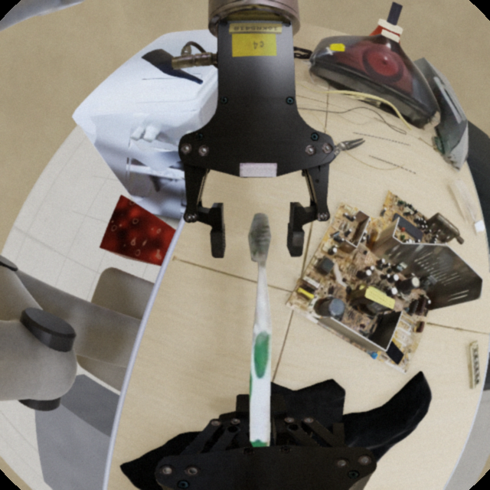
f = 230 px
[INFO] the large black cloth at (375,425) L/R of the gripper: Right.
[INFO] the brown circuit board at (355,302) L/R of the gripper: Right.
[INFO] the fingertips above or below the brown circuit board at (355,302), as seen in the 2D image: Below.
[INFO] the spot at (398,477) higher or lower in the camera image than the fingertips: Lower.
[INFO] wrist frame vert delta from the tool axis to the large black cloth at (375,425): 5 in down.
